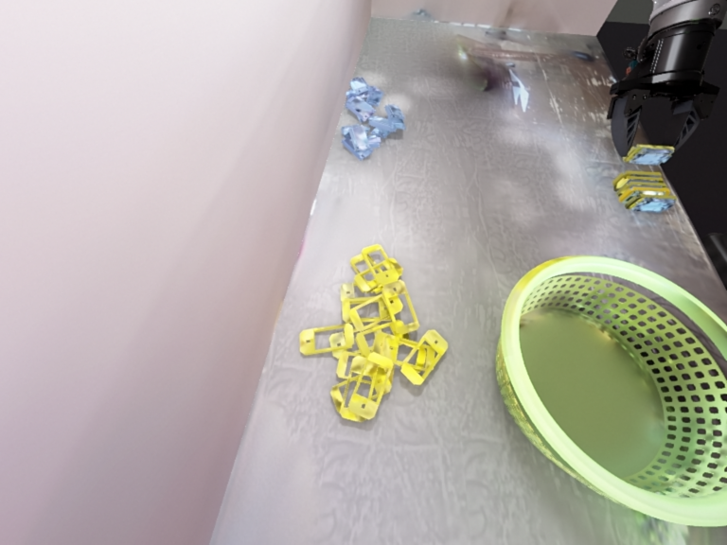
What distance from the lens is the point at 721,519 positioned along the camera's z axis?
0.21 m

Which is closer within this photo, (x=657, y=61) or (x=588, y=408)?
(x=588, y=408)

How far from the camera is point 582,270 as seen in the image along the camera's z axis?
1.063 feet

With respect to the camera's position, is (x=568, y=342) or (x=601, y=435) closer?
(x=601, y=435)

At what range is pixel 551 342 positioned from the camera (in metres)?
0.35

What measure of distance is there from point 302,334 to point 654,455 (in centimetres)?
38.7

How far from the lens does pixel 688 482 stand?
0.26 metres

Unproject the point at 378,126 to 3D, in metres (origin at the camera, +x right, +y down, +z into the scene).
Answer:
(0.026, -0.262, 0.517)

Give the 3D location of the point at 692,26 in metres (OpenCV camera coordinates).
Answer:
(0.442, -0.332, 0.389)

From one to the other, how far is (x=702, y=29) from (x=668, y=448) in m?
0.53

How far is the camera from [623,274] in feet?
1.05

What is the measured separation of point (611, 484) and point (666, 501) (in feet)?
0.13

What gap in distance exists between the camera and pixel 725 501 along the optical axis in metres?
0.22

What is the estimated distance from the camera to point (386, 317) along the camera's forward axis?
0.34m

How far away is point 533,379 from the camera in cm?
32.7

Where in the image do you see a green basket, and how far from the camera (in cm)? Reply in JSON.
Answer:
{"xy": [612, 393], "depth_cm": 32.3}

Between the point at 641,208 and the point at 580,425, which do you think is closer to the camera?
the point at 580,425

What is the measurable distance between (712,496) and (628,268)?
0.20 meters
